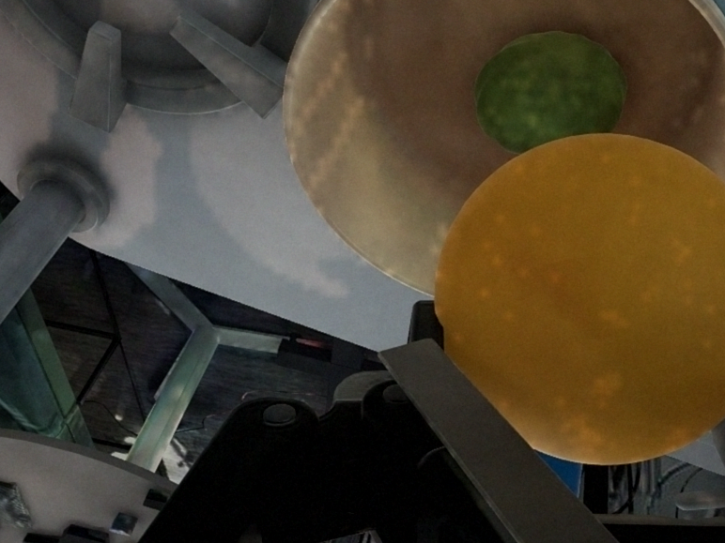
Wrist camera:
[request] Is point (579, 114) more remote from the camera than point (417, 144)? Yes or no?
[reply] No.
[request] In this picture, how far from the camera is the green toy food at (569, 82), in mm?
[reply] 218 mm.
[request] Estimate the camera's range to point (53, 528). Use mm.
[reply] 1886 mm.
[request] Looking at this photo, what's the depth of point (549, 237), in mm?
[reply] 130 mm.
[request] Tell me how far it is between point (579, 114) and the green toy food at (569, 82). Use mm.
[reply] 10 mm.
